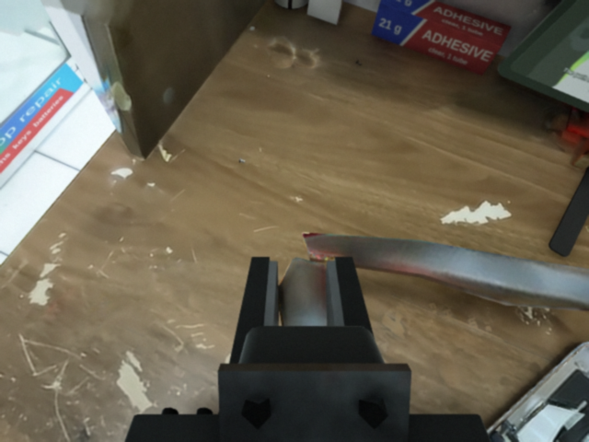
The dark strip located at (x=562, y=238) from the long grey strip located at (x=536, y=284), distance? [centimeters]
15.0 cm.
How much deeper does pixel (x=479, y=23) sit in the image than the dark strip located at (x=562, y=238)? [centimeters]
5.0 cm.
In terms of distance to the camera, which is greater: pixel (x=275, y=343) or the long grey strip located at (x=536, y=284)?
The long grey strip located at (x=536, y=284).
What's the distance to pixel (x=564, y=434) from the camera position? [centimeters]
20.7 cm.
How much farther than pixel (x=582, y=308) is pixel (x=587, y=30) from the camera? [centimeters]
13.0 cm.
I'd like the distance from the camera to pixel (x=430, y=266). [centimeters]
15.4 cm.
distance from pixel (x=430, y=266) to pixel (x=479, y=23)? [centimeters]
26.8 cm.
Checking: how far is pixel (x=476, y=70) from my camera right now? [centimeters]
33.3 cm.
